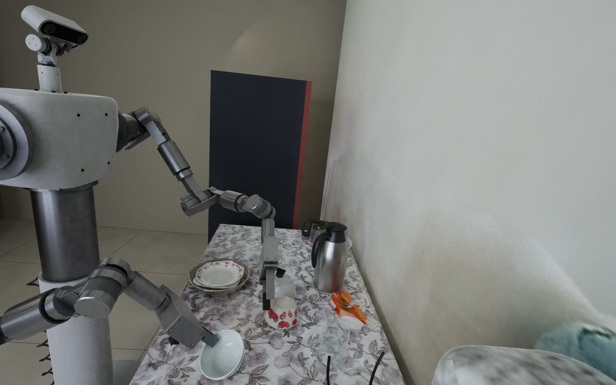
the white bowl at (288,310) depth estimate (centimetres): 96
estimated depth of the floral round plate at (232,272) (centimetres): 121
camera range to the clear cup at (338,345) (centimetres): 81
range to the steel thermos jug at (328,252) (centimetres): 113
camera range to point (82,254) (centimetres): 86
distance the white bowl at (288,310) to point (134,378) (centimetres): 44
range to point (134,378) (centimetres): 74
